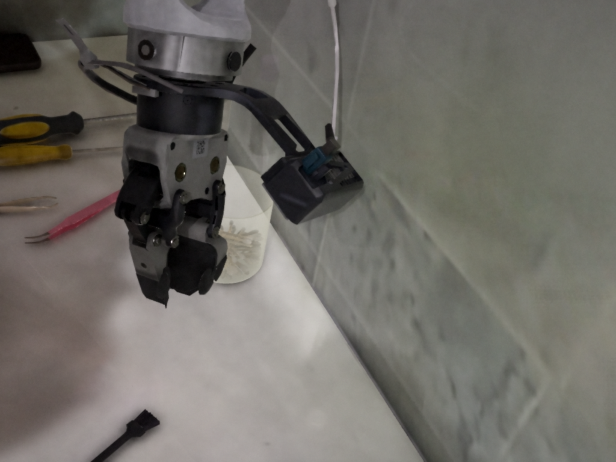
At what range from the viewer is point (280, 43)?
635 mm

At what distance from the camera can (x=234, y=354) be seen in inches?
22.86

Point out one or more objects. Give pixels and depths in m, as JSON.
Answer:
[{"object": "small yellow screwdriver", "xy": [39, 152], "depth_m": 0.707}, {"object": "beige tweezers", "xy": [5, 207], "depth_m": 0.652}, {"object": "pink tweezers", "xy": [65, 225], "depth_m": 0.645}, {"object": "small black brush", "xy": [138, 424], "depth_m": 0.512}]

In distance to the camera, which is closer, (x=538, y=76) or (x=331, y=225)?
(x=538, y=76)

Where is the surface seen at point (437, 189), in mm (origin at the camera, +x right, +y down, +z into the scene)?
(85, -27, 470)

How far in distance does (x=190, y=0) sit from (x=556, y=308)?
23.18 inches

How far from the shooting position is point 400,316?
0.545m

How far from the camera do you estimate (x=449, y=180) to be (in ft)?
1.497

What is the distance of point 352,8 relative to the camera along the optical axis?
0.517m

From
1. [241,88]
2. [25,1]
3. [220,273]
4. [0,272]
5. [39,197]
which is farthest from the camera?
[25,1]

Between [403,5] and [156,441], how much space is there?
13.58 inches

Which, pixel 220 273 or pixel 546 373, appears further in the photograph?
pixel 220 273

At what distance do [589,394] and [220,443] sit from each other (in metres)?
0.261

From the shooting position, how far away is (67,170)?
0.717 metres

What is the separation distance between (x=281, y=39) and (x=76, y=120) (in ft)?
0.825

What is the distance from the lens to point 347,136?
1.842ft

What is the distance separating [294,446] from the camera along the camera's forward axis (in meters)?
0.527

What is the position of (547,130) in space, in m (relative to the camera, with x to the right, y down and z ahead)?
(0.125, -0.053, 0.373)
